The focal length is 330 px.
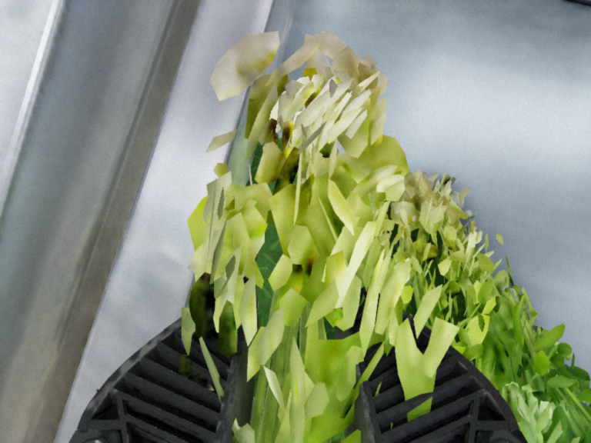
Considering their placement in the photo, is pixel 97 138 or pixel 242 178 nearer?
pixel 97 138

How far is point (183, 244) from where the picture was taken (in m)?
0.151

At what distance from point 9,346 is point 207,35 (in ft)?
0.523

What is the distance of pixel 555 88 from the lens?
0.762 feet

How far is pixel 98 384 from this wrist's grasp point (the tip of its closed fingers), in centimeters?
10.5

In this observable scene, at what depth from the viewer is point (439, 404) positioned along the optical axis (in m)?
0.060

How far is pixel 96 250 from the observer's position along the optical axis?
6.54 inches

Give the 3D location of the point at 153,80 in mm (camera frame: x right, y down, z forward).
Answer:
(-77, -76, 180)

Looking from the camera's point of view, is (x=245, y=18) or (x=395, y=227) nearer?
(x=245, y=18)

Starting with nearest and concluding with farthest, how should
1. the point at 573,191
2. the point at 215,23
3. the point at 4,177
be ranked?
the point at 4,177, the point at 215,23, the point at 573,191

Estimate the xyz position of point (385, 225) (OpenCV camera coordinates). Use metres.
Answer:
(0.047, 0.002, 0.172)

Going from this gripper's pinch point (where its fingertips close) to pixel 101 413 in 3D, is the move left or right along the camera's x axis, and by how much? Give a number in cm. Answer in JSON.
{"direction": "left", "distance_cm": 3.4}

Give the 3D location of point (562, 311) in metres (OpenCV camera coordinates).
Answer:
(0.166, 0.056, 0.207)

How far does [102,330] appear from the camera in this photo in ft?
0.474

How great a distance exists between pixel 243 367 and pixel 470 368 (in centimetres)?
4.4

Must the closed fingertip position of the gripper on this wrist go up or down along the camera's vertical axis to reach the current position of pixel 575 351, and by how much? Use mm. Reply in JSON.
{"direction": "down", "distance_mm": 54}

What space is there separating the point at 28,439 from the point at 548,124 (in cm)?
34.4

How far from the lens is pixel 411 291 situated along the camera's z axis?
0.148m

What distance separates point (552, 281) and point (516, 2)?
200 mm

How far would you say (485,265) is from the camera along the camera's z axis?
15.9 cm

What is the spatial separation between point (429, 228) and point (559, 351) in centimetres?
8.6

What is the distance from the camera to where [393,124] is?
226mm

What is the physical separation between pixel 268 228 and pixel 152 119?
0.092 meters

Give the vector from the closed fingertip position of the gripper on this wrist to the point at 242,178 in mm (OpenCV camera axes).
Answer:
(-32, -51, 102)

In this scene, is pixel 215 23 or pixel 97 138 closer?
pixel 97 138

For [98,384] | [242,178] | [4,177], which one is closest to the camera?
[4,177]

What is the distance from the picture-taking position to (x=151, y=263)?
0.490 feet
